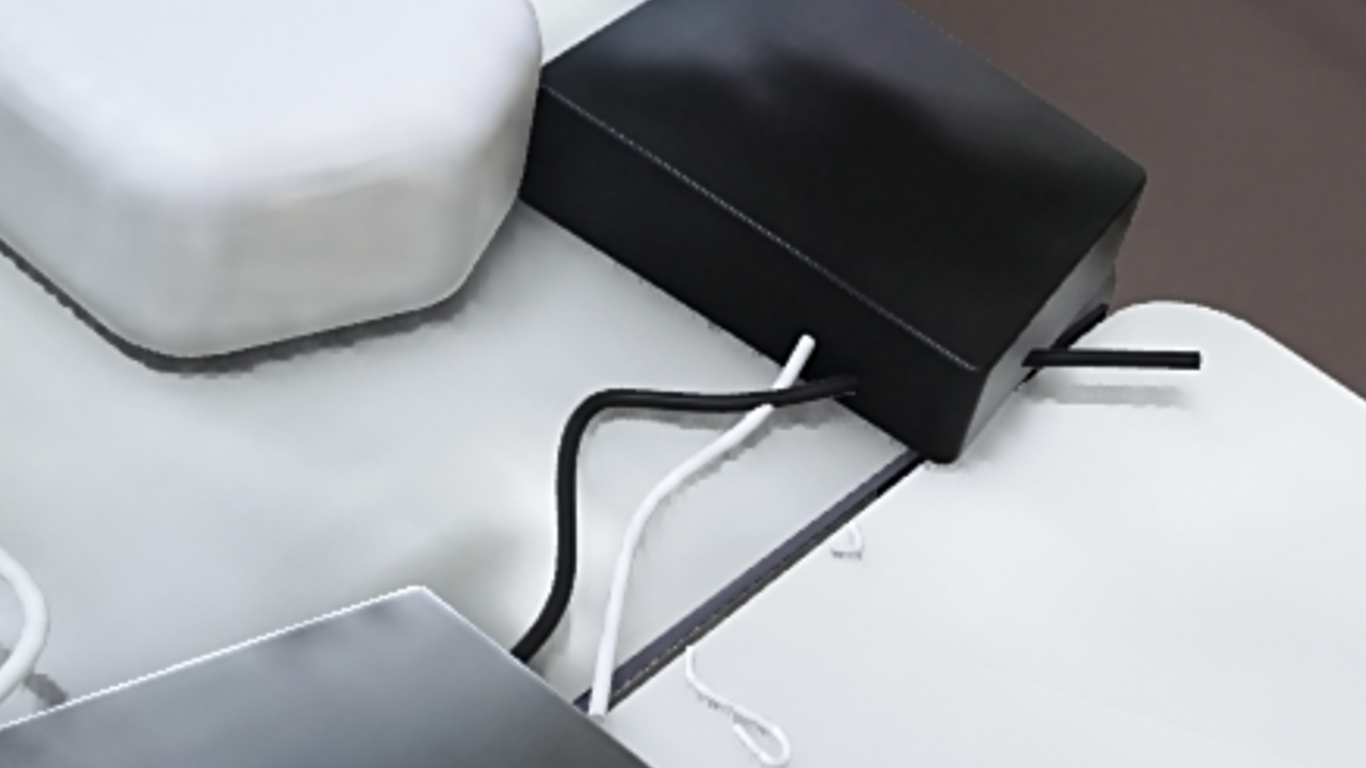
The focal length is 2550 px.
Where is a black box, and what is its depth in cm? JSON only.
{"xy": [903, 211], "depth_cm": 67.9}
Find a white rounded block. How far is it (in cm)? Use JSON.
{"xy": [155, 7], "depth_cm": 61.7}
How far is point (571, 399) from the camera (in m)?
0.664
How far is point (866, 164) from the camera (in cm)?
68.7
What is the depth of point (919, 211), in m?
0.681
